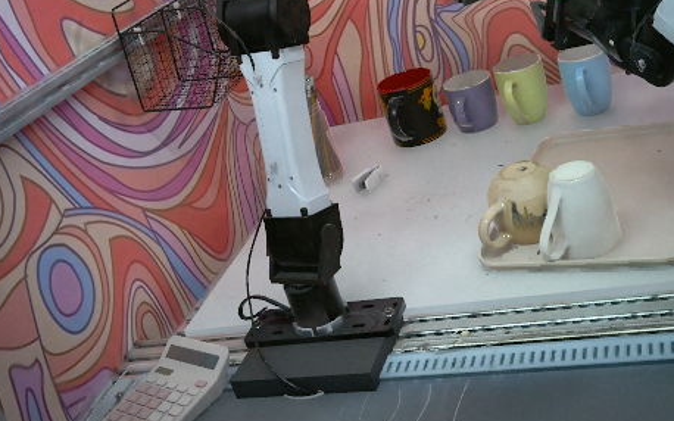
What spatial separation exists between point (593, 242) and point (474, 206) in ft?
0.870

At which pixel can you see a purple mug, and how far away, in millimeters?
[461, 93], 1501 millimeters

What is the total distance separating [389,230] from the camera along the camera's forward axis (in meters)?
1.311

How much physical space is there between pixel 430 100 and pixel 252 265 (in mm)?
446

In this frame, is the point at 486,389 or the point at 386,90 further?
the point at 386,90

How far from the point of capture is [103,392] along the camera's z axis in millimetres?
1169

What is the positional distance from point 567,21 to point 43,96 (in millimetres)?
658

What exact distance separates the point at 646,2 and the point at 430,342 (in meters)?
0.450

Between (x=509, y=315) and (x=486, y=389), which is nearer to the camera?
(x=486, y=389)

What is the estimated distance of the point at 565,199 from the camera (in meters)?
1.041

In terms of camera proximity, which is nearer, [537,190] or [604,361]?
[604,361]

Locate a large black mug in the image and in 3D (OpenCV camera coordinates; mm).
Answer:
(418, 97), at (143, -196, 1528)

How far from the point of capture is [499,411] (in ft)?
2.912

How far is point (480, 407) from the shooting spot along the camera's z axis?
2.962ft

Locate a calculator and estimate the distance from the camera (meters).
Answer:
(177, 386), 1.082 meters

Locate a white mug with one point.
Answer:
[583, 199]

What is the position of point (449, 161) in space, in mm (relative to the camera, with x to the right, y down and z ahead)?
(188, -82, 1466)

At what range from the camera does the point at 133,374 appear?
47.16 inches

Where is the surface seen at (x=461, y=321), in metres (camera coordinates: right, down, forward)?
(0.148, 0.132, 1.047)

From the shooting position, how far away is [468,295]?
108.5cm

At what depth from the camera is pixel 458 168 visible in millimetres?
1428
